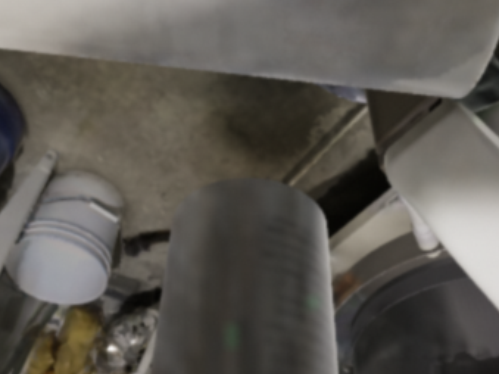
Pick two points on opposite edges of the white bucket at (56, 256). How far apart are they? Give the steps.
Physical size ≈ 34.1 cm
Edges: (45, 301), (105, 179)
Size in pixels = √((105 − 45)² + (301 − 179)²) = 136 px
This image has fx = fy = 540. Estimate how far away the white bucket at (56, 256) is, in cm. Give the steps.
Depth = focal length × physical size / size in pixels = 540 × 34.1 / 136 = 135.4 cm
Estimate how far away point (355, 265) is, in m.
0.968
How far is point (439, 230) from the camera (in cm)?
29.8
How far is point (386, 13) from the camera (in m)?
0.205
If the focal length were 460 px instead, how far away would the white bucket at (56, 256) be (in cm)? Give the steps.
Depth = focal length × physical size / size in pixels = 460 × 34.1 / 136 = 115.3 cm
